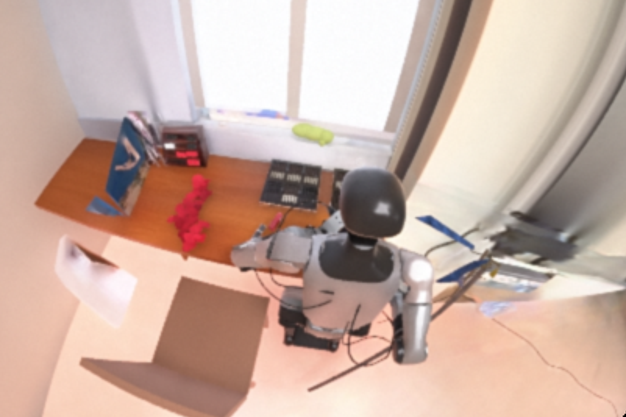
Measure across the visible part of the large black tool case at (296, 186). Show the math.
True size ≈ 22.4 cm
Opposite edges: (265, 182), (319, 190)
Apparent size = sqrt((319 - 265)^2 + (190 - 182)^2) = 55 px
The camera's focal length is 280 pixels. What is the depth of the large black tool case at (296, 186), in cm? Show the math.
Distance from the camera = focal length * true size / apparent size = 280 * 22.4 / 55 = 114.0 cm
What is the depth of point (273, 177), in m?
1.16
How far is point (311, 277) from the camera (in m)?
0.53
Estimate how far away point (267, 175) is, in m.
1.16
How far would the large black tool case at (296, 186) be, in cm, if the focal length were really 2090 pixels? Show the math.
Distance from the camera = focal length * true size / apparent size = 2090 * 22.4 / 55 = 851.2 cm
